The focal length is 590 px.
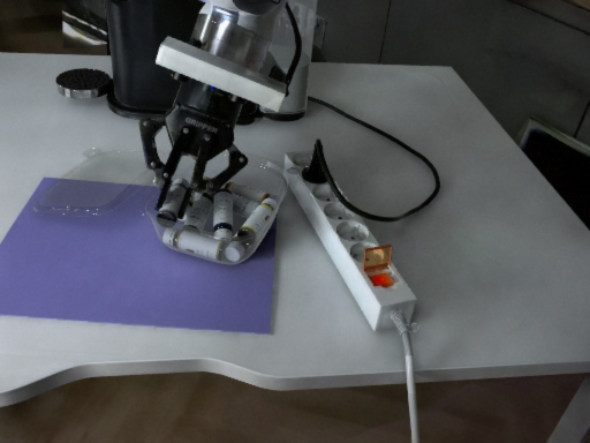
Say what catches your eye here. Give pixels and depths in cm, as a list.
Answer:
- white bottle [219,207]: 73.8 cm
- black power cord [433,171]: 90.8 cm
- white power strip [377,298]: 63.0 cm

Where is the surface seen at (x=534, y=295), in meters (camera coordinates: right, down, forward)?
(0.291, 0.090, 0.716)

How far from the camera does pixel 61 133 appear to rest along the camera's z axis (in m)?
0.920

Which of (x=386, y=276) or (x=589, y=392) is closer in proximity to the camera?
(x=386, y=276)

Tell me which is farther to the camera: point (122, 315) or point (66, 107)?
point (66, 107)

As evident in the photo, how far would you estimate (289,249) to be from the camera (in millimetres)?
744

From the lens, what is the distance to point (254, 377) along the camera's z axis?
59.4 cm

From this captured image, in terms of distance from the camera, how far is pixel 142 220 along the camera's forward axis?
2.496 feet

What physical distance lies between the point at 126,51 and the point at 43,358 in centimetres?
52.5

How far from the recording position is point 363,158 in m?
0.940

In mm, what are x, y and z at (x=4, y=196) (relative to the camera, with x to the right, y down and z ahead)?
(-386, -33, 779)

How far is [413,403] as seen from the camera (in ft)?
1.961

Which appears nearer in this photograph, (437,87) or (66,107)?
(66,107)

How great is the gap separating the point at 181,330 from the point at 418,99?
0.716 m

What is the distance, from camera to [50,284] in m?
0.657

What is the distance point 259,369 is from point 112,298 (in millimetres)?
187

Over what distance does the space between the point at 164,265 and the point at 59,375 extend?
0.175 m

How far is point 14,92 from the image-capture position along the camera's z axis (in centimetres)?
101.3
